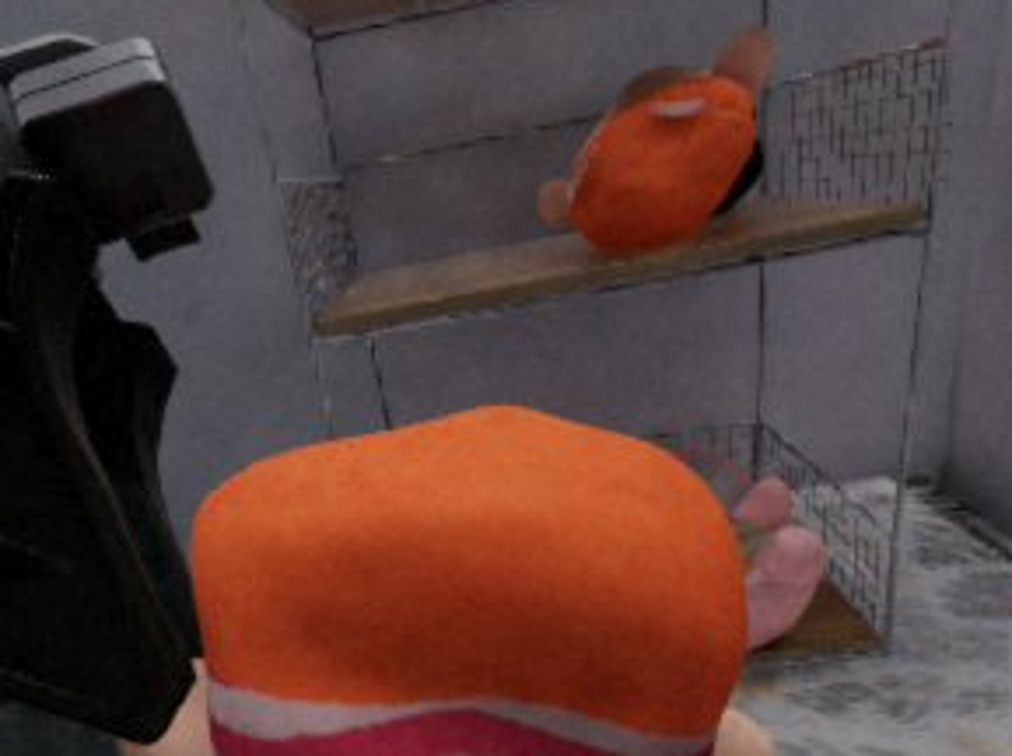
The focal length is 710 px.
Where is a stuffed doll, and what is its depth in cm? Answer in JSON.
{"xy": [656, 134], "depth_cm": 32.9}
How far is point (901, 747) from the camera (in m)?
0.364
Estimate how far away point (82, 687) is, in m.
0.120
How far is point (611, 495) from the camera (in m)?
0.086
